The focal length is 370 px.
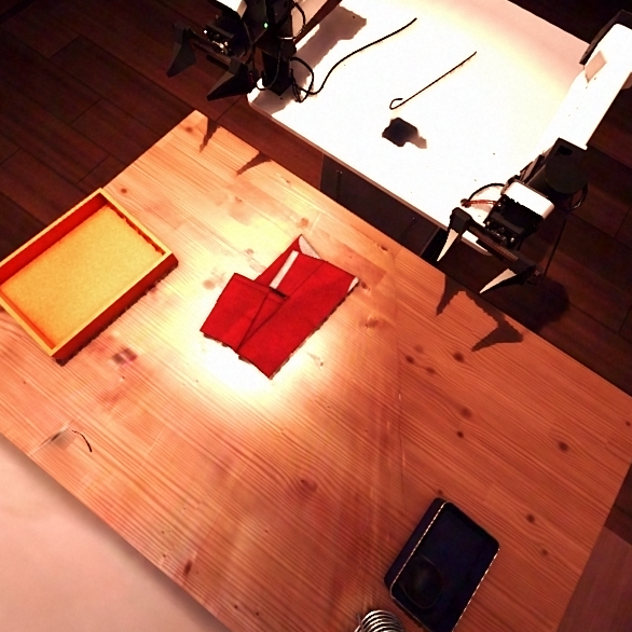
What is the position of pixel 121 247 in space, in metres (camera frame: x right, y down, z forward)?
(-0.392, -0.137, 0.759)

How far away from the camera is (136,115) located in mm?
1781

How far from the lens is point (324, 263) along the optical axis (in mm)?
759

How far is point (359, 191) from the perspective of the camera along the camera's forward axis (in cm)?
113.6

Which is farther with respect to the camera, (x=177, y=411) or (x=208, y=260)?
(x=208, y=260)

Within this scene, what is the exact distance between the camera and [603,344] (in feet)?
5.061

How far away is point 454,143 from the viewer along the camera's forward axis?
86.6cm

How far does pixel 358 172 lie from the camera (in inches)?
32.82

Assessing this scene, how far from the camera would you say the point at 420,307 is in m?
0.755

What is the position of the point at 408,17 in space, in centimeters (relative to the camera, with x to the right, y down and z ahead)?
(24.2, -77.9, 98.5)

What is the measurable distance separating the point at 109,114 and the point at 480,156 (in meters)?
1.726

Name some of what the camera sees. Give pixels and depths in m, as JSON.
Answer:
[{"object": "dark blue box", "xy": [439, 536], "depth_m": 0.624}]

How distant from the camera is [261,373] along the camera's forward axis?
0.698 m

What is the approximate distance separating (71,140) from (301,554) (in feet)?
6.417

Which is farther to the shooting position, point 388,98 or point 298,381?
point 388,98

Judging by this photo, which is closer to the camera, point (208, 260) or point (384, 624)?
point (384, 624)

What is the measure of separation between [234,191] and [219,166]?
0.239ft

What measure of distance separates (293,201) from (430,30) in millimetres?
620
